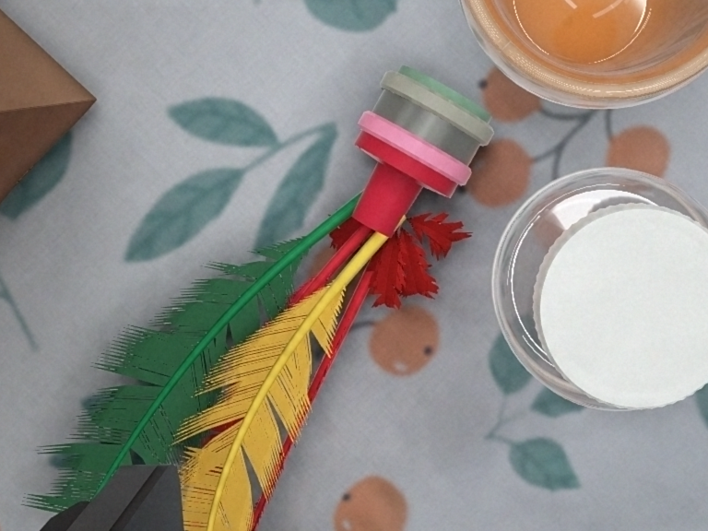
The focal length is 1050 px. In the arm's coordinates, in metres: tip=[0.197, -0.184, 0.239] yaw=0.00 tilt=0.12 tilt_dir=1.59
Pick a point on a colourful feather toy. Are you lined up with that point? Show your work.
Colourful feather toy: pixel (421, 137)
Going straight down, the gripper lands at: (478, 322)
Error right in the picture ≈ -0.015 m
Error up in the picture ≈ 0.059 m
Picture right, in the arm's axes = (cos(yaw), sin(yaw)) = (cos(0.00), sin(0.00)) = (1.000, 0.000)
Picture up, in the arm's axes = (-sin(yaw), cos(yaw)) = (0.000, 1.000)
Move = error right * picture right + error up * picture up = -0.015 * (1.000, 0.000) + 0.059 * (0.000, 1.000) = (-0.015, 0.059) m
Goal = tip + move = (0.197, -0.184) + (-0.015, 0.059) = (0.182, -0.125) m
Length of the move = sqrt((-0.015)^2 + 0.059^2) = 0.061 m
Lined up (within 0.02 m)? 0.061 >= 0.02, so no
